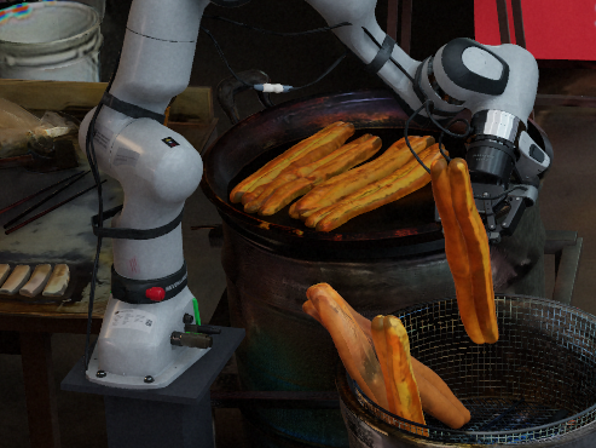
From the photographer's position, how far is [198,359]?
450.5 cm

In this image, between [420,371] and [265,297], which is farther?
[265,297]

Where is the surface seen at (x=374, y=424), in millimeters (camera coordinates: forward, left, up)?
(4338, -116, -305)

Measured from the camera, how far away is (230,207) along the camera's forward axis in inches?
193.07

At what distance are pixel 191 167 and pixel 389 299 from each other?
0.65 meters

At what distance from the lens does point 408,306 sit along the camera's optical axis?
4658 millimetres

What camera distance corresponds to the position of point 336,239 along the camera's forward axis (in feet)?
15.69

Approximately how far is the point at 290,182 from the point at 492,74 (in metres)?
0.77

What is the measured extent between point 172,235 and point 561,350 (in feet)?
2.24

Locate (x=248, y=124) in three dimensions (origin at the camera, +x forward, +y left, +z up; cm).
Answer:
(523.1, 9.1, 18.3)

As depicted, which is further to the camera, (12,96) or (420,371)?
(12,96)

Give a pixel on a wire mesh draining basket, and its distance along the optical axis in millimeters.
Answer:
(559, 418), 4639 millimeters

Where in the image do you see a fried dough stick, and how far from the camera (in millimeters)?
(463,262), 4288 millimeters

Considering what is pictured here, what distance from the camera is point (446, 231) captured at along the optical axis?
4.25m

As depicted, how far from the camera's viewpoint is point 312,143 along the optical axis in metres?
5.20

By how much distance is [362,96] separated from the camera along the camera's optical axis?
531.7 cm

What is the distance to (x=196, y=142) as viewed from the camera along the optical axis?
213.70 inches

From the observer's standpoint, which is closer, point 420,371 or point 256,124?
point 420,371

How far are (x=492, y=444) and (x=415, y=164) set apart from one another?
0.95 m
